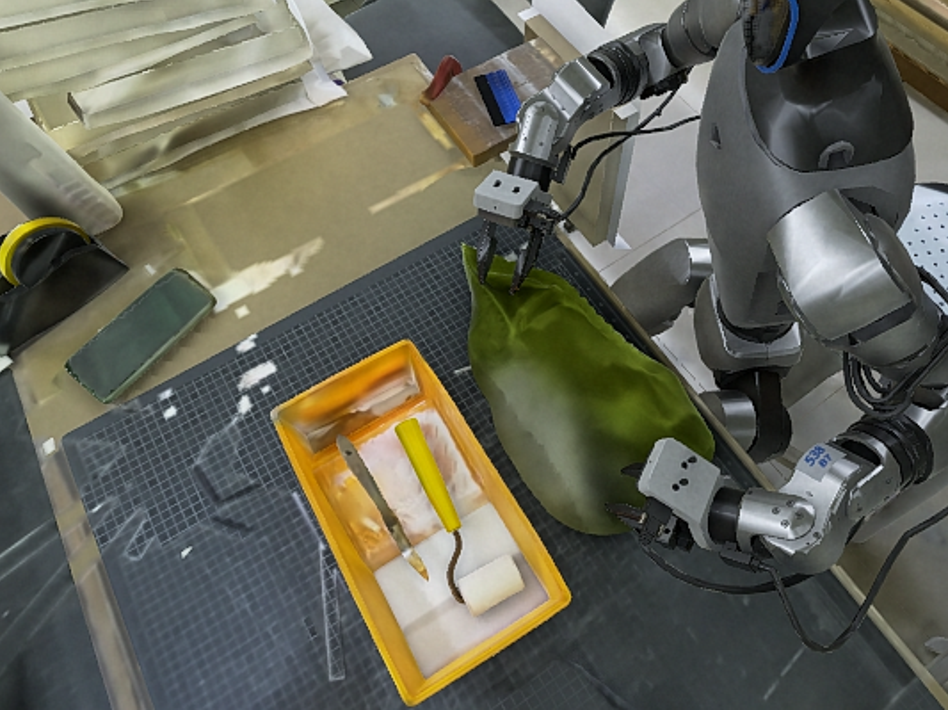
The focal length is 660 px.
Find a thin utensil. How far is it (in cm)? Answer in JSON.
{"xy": [402, 545], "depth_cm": 61.9}
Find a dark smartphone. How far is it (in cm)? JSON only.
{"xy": [157, 317], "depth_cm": 75.2}
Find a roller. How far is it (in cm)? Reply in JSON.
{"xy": [479, 584], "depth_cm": 59.6}
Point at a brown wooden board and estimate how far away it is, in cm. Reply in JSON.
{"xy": [470, 129], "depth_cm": 86.6}
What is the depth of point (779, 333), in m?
0.787
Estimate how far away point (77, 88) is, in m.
0.739
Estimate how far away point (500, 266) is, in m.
0.763
